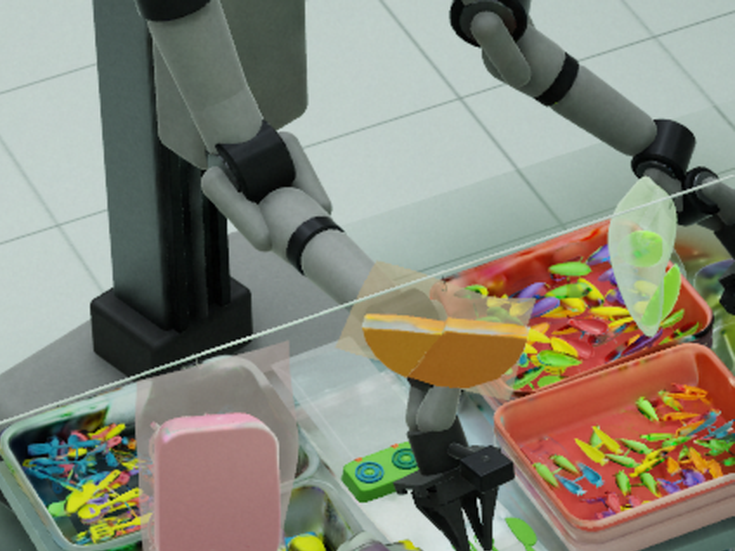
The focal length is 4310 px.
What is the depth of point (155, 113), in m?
4.933
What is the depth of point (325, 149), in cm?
583.7
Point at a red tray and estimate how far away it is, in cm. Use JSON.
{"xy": [538, 425], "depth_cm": 458.4}
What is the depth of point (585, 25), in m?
6.015
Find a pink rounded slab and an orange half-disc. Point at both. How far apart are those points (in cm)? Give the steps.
Pink rounded slab: at (191, 473), depth ≈ 417.8 cm
Orange half-disc: at (455, 326), depth ≈ 421.8 cm
Gap in the image plane ≈ 29.5 cm
Depth gap = 421.8 − 417.8 = 4.0 cm
Distance = √(gap in the image plane² + depth gap²) = √(29.5² + 4.0²) = 29.8 cm
